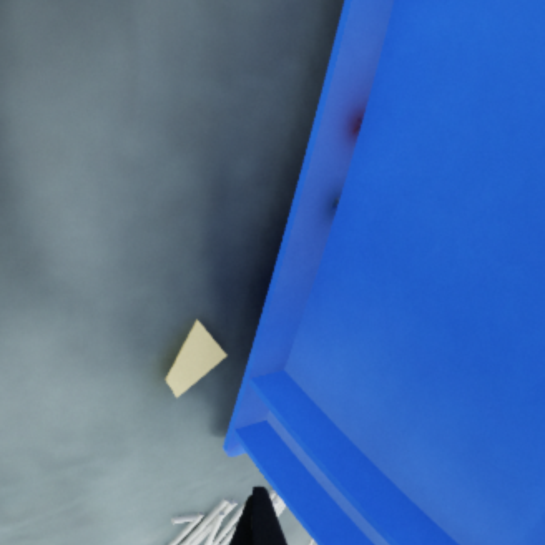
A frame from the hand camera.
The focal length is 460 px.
How far from the camera would you say the yellow paper scrap located at x=203, y=358 is?
=> ~169 millimetres
Which is further off, pixel x=283, y=29 or pixel x=117, y=532?
=> Pixel x=117, y=532
What's the depth of pixel x=50, y=80 in this frame?
=> ~93 millimetres
Depth to pixel x=231, y=524, please.
=> ~272 millimetres
Please report the distance between the lens and pixel x=457, y=245.
=> ~121 millimetres
